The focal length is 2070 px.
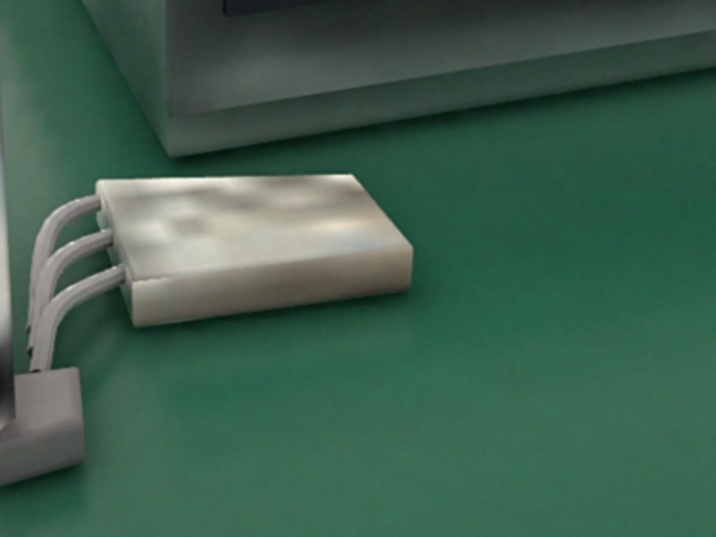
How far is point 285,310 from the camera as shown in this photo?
0.239m

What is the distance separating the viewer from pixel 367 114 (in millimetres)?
284

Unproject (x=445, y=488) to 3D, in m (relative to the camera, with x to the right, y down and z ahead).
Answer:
(0.009, 0.022, 0.208)

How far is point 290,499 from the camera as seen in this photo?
205 mm

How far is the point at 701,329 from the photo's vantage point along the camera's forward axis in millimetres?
240

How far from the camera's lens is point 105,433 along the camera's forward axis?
0.214 metres

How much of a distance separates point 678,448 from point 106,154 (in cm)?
9.6

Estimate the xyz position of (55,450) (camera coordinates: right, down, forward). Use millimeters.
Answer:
(-30, 18, 205)

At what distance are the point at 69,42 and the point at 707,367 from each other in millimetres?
123

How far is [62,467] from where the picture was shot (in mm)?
206

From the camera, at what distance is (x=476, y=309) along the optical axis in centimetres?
24.2

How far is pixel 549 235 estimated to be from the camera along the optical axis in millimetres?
259

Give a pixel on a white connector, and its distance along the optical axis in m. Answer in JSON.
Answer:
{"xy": [147, 224], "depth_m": 0.242}
